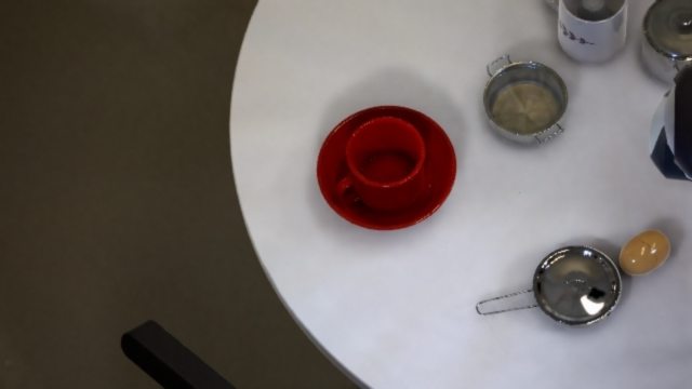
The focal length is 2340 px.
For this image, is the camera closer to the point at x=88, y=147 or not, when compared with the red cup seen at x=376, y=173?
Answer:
No
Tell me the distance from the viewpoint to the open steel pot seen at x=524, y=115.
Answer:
9.2 ft from the camera.
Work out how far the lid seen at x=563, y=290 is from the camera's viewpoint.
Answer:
The depth is 8.8 ft.
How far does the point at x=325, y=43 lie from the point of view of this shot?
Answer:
Its depth is about 9.4 ft.
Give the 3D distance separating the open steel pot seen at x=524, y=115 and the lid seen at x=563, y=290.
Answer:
Around 0.8 ft.
